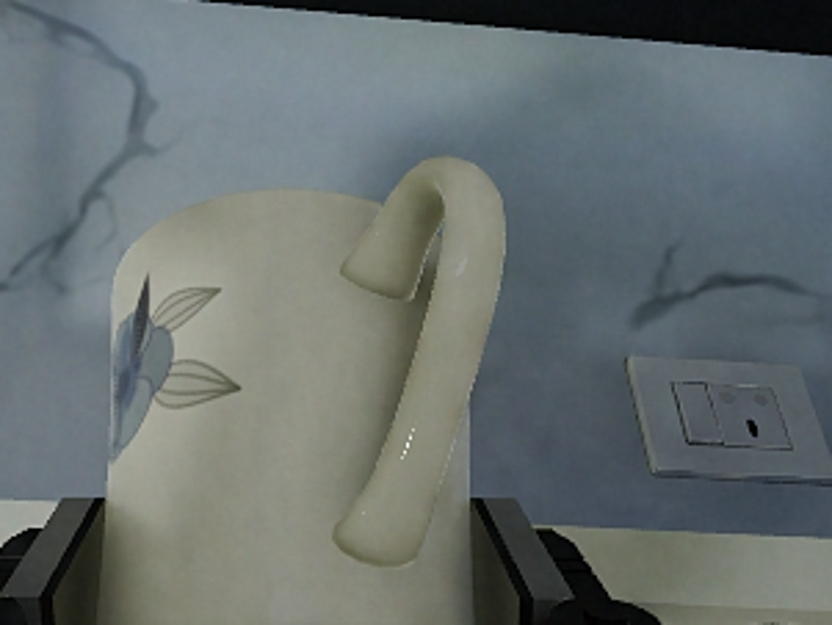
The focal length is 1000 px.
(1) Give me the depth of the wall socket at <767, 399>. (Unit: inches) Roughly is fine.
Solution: About 26 in from the camera.
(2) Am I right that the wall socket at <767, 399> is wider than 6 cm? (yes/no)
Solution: Yes.
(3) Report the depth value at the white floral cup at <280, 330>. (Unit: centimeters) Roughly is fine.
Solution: Approximately 14 cm.
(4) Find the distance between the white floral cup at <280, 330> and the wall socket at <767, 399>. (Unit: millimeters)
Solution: Somewhere around 604 mm.
